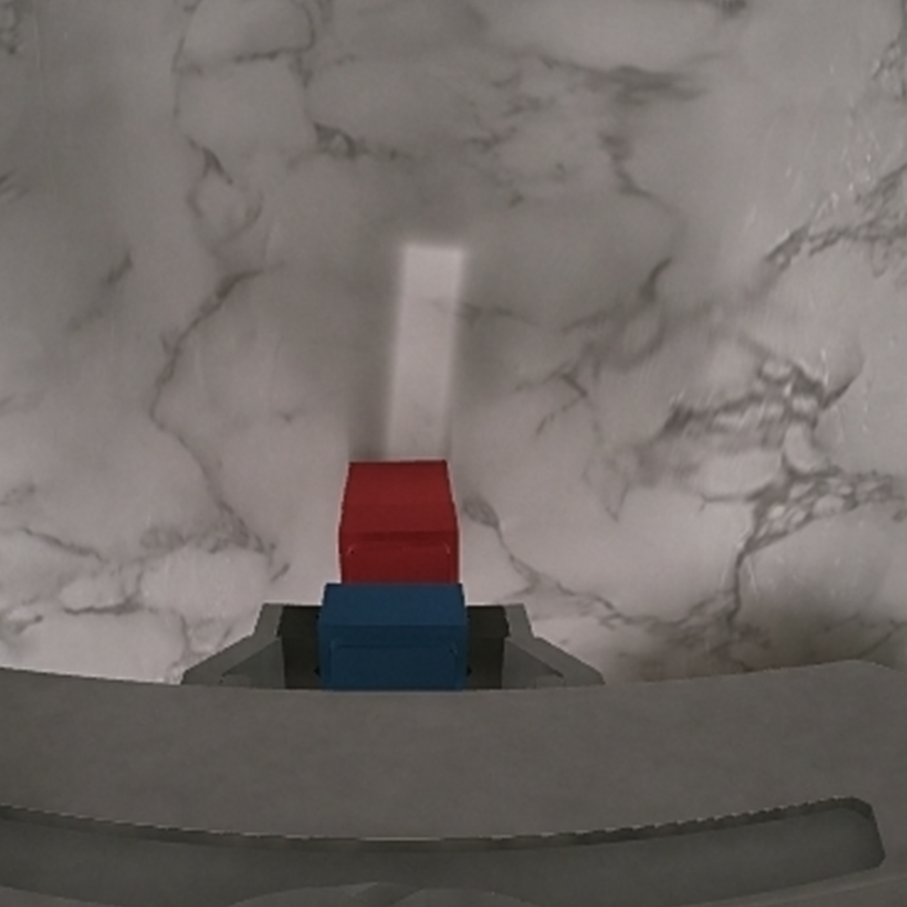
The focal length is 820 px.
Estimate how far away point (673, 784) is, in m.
0.11
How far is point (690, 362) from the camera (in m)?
0.26
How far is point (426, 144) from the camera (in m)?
0.24
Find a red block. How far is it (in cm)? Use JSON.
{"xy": [379, 468], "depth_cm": 25.9}
